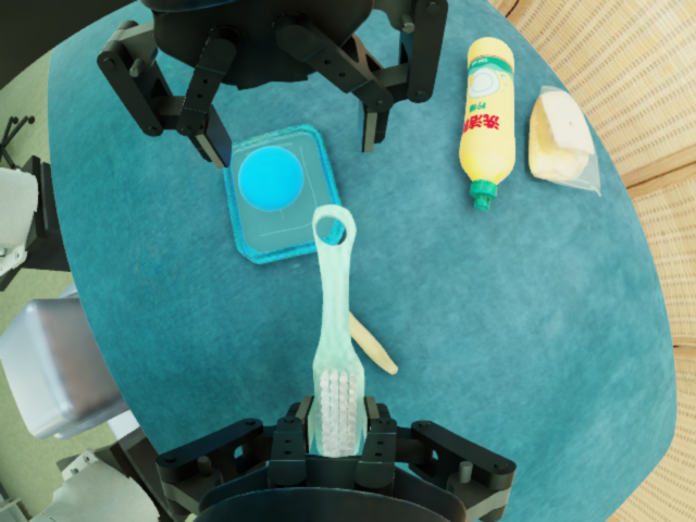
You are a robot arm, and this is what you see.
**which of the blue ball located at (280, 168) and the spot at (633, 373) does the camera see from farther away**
the spot at (633, 373)

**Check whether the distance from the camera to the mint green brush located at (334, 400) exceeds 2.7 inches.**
yes

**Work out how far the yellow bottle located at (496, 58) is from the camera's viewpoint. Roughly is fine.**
about 10 inches

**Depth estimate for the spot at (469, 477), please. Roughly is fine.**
about 3 inches

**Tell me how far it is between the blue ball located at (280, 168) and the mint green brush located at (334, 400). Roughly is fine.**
about 7 inches

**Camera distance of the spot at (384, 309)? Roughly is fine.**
about 12 inches

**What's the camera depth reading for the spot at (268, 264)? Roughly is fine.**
about 12 inches

